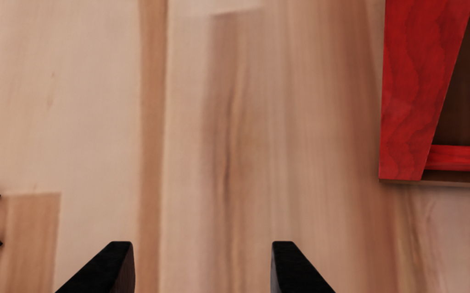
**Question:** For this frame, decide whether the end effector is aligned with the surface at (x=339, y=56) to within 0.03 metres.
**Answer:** No

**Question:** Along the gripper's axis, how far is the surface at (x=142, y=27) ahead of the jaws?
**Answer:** I'd say 0.159 metres.

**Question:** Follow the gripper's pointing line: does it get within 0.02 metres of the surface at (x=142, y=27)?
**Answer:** No

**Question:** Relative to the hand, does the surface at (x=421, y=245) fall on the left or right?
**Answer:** Right, I think.

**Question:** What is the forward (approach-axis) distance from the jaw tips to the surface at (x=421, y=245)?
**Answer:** 0.068 metres.

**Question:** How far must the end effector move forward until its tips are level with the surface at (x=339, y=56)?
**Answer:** Approx. 0.127 metres.

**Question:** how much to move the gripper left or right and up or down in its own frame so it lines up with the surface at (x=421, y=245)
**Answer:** It's 0.070 metres right and 0.048 metres down.

